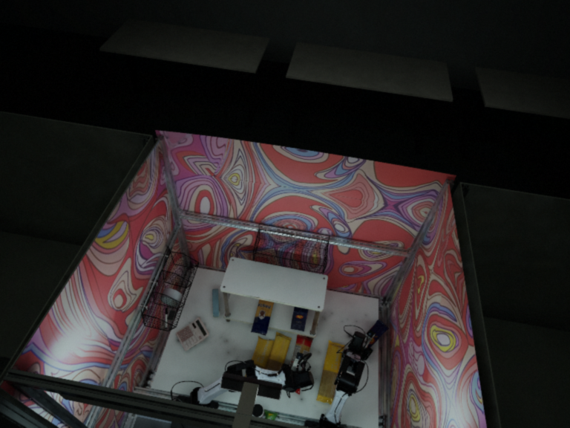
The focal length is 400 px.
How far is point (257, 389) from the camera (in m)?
1.07
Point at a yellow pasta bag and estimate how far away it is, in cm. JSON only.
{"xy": [265, 348], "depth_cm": 207.1}
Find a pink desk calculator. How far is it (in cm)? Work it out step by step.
Position in the image: (187, 337)
Endpoints: (180, 342), (204, 326)
Span in pixels = √((204 - 180)² + (342 - 326)²) = 29 px
Actual span ≈ 14.6 cm
Depth = focal length · actual span / span in pixels = 400 · 14.6 / 29 = 201.4 cm
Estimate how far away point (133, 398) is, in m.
1.02
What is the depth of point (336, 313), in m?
2.25
